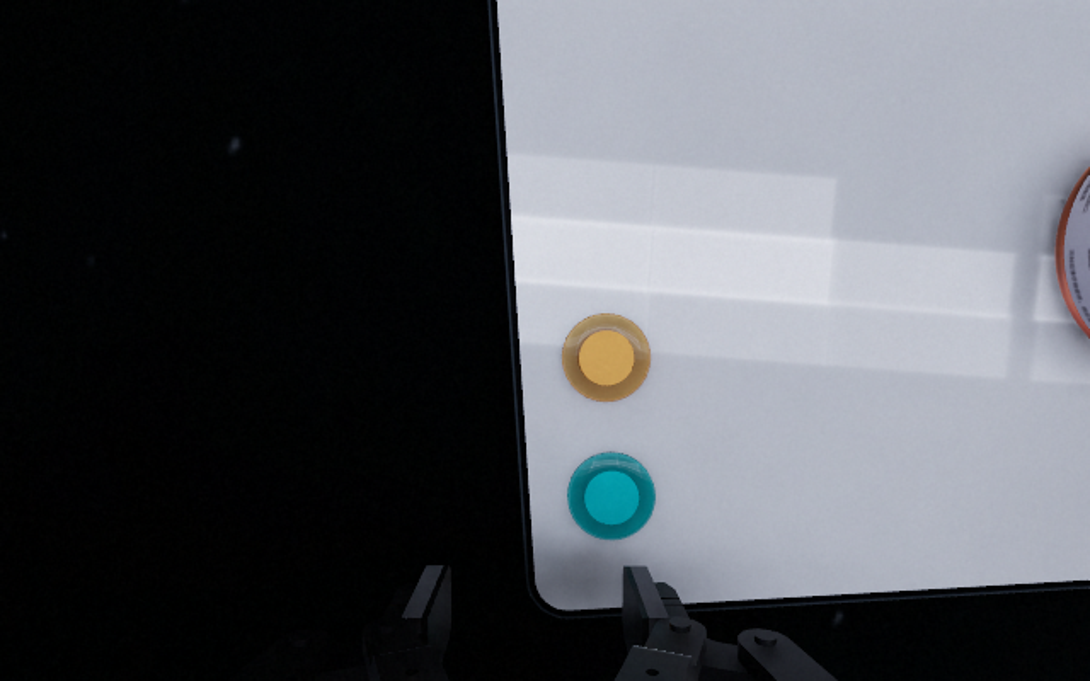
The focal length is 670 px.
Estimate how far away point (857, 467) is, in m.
0.230
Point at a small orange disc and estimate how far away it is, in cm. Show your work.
Location: (591, 366)
Edges: (562, 357), (650, 357)
Apparent size = 650 − 562 = 88 px
True size ≈ 2.9 cm
Distance from the camera = focal length × true size / apparent size = 670 × 2.9 / 88 = 22.1 cm
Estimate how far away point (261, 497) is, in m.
0.235
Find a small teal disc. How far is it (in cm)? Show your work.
Location: (600, 491)
Edges: (567, 495), (655, 495)
Apparent size = 655 − 567 = 88 px
True size ≈ 3.0 cm
Distance from the camera = focal length × true size / apparent size = 670 × 3.0 / 88 = 22.8 cm
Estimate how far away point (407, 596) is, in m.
0.186
